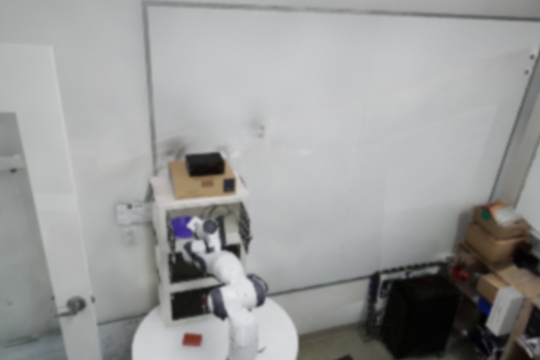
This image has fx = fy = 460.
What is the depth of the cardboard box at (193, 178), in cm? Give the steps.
Actual size ~ 33.0 cm
Edge pixels: (169, 181), (235, 175)
Apparent size = sqrt((235 - 169)**2 + (181 - 175)**2) = 66 px
Distance from the camera = focal length * actual size / apparent size = 460 * 33.0 / 66 = 230.0 cm
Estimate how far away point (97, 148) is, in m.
2.327
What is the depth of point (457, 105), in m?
2.999
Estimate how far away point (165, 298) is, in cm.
254.0
